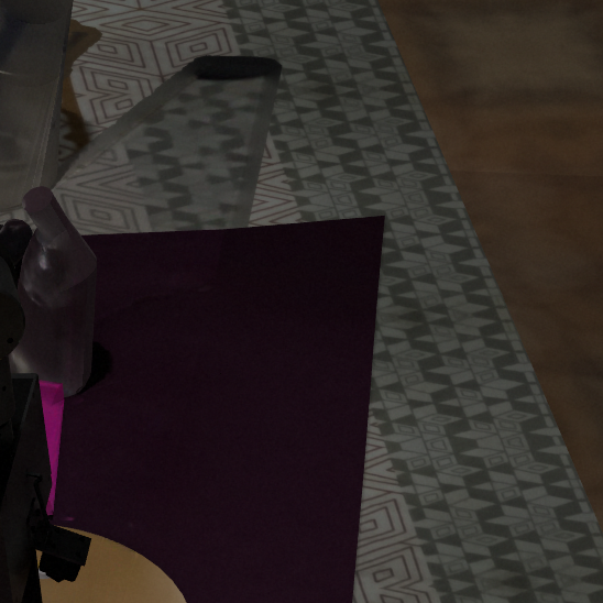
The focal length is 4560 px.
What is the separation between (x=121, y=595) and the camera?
2.954m

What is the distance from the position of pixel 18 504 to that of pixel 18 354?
43.0 centimetres

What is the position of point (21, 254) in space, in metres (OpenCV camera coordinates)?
(-0.201, -0.034, 3.275)

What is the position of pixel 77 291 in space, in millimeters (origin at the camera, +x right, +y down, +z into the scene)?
(-153, -7, 3107)

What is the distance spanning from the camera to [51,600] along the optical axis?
2.943 m

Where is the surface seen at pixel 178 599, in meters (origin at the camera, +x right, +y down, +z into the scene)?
(-0.080, 0.193, 2.957)

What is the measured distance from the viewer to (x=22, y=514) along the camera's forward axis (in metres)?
2.754

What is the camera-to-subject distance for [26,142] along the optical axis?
10.999 feet

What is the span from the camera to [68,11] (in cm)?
331.8

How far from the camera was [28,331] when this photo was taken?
10.326 feet

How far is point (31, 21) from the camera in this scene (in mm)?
3326

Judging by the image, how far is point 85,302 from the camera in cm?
311.9

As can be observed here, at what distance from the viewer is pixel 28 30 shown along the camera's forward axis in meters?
3.330
